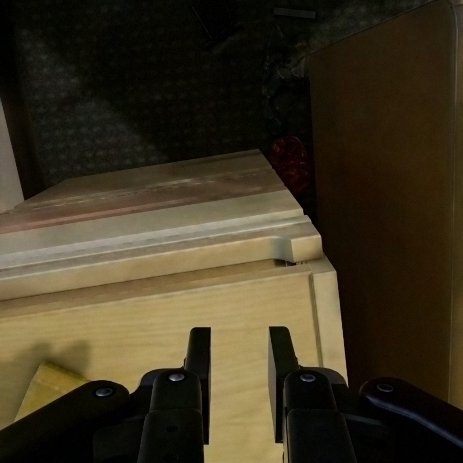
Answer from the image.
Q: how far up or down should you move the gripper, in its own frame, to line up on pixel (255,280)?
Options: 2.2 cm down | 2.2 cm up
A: 2.2 cm down
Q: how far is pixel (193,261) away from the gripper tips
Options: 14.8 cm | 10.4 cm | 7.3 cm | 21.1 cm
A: 21.1 cm
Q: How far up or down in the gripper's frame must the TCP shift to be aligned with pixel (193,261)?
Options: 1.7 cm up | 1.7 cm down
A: 1.7 cm down
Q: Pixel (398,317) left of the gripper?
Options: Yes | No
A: No
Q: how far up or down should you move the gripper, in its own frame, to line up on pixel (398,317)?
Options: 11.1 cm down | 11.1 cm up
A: 11.1 cm down
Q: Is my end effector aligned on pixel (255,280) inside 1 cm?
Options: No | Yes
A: No
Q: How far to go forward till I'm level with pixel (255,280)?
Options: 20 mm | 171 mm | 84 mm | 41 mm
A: 171 mm
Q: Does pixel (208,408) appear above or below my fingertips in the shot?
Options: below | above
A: below
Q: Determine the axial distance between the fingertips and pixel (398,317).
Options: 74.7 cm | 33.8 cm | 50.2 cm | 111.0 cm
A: 33.8 cm
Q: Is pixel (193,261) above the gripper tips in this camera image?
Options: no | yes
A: yes
